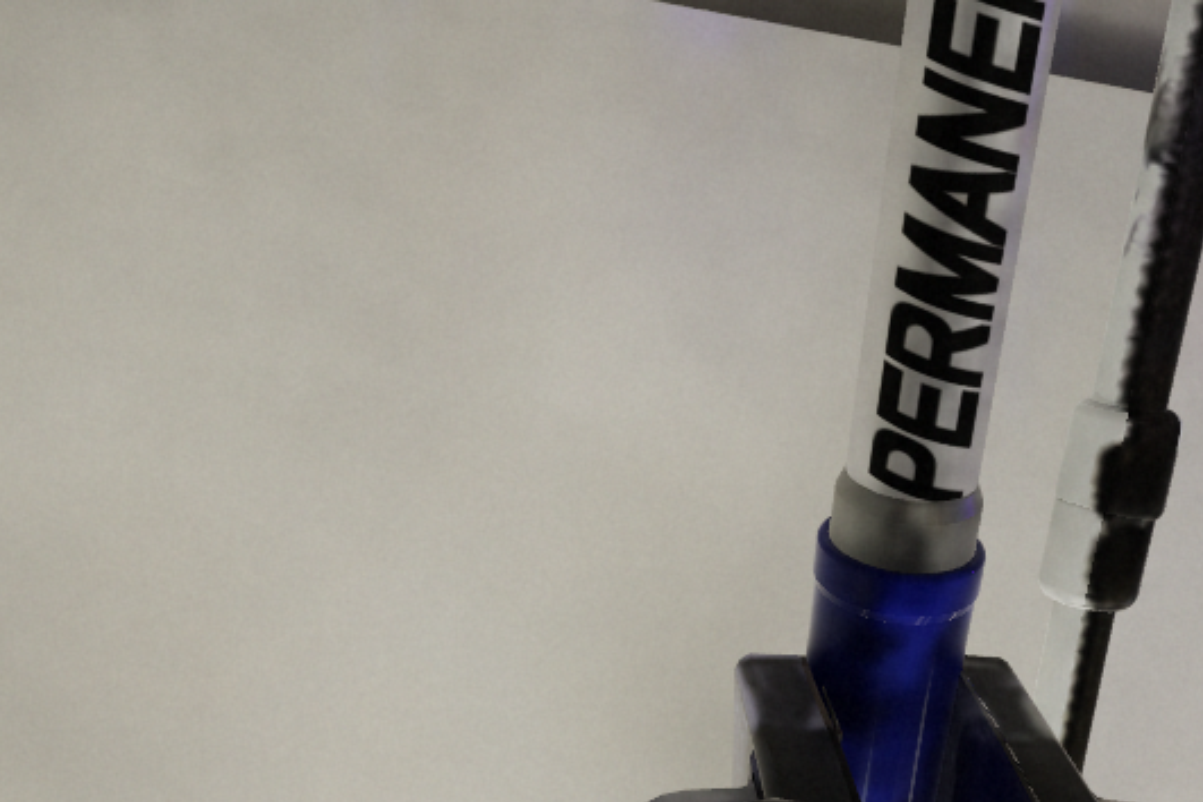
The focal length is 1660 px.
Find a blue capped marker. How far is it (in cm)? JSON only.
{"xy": [886, 485], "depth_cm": 15.1}
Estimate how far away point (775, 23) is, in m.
0.610
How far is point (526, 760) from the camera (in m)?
0.663
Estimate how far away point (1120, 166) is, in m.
0.700
